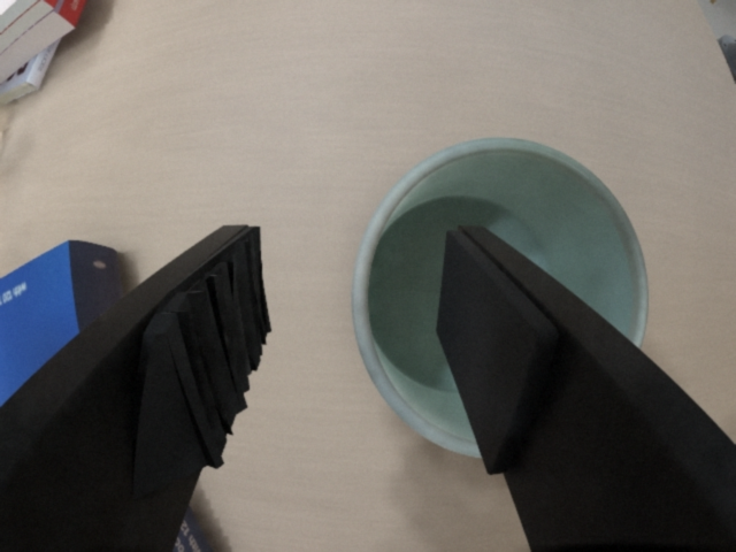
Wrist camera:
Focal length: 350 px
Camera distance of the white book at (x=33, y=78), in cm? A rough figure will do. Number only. 18
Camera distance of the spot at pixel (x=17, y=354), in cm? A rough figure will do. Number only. 14
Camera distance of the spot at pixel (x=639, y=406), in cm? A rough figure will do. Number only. 2
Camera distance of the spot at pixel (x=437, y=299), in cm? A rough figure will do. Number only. 17
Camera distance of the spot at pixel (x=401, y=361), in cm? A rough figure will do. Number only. 16
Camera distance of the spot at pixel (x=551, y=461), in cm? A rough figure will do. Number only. 3
